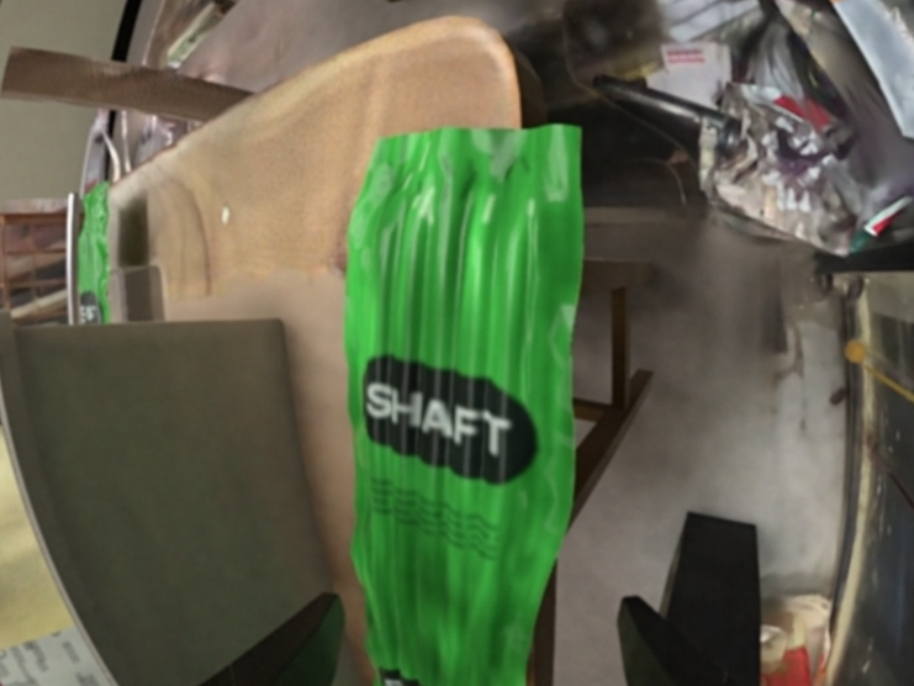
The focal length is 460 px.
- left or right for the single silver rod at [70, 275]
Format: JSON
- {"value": "left"}
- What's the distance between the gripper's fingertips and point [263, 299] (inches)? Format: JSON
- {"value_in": 5}
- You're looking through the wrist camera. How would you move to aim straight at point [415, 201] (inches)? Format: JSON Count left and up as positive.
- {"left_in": 1, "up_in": 4}
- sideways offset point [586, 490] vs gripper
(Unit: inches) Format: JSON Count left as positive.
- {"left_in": -3}
